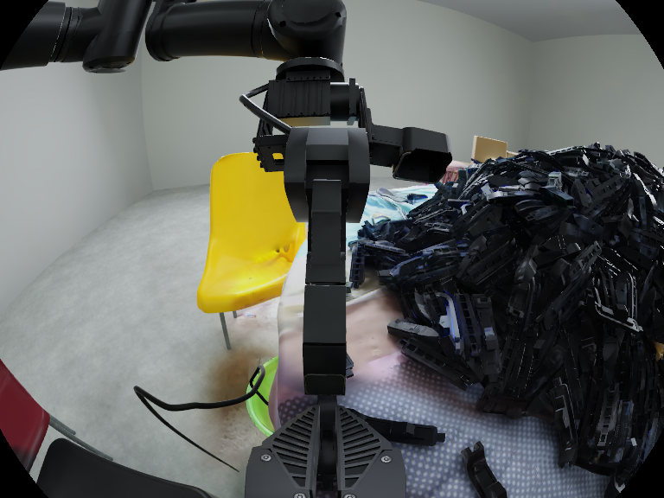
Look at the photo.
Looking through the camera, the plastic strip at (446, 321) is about 0.206 meters away.
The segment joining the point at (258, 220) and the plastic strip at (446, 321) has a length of 1.146 meters.
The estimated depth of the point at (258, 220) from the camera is 1.237 meters.
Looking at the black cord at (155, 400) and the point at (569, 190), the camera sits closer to the black cord at (155, 400).
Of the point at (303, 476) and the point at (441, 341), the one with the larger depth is the point at (441, 341).
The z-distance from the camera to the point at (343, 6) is 0.172 meters.
